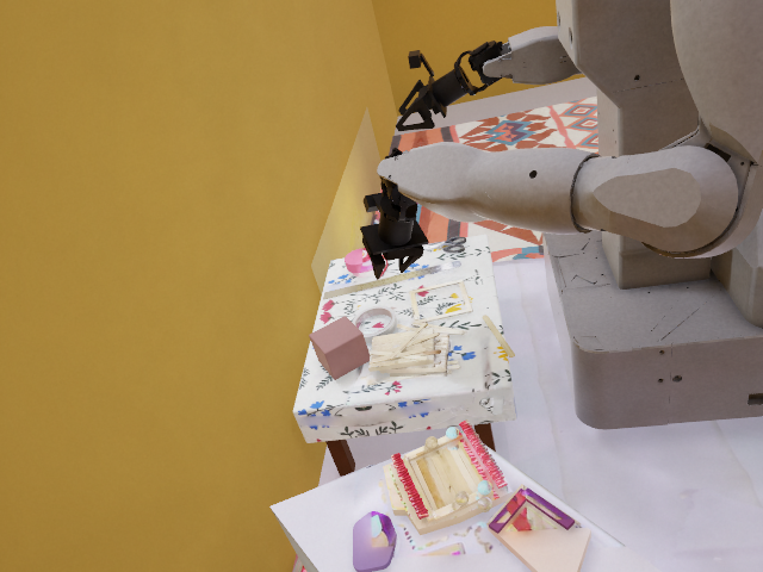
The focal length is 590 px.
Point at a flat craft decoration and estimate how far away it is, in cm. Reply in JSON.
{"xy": [515, 523], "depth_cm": 72.4}
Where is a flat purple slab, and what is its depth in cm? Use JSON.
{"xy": [366, 548], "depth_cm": 75.0}
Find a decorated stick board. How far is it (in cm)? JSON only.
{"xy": [465, 491], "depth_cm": 76.4}
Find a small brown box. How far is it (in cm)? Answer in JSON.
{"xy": [337, 341], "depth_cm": 111.1}
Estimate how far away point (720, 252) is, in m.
0.616
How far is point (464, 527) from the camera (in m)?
0.751
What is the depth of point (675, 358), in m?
0.971
